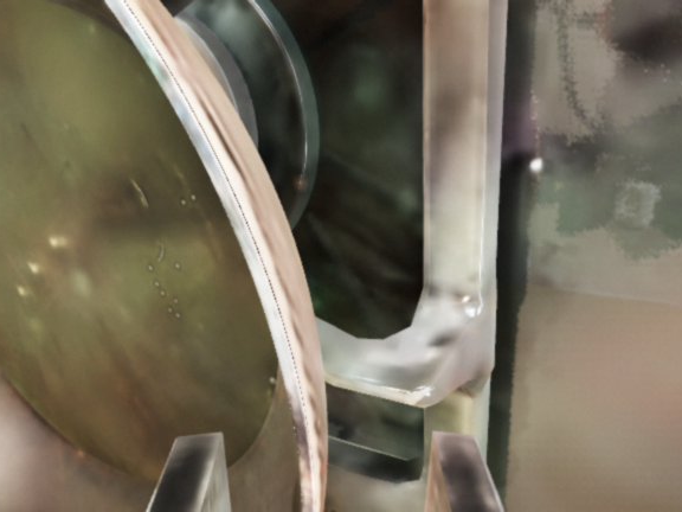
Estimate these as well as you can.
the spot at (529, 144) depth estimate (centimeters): 13.9
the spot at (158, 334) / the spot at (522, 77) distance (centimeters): 11.3
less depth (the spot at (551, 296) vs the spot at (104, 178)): spot at (104, 178)
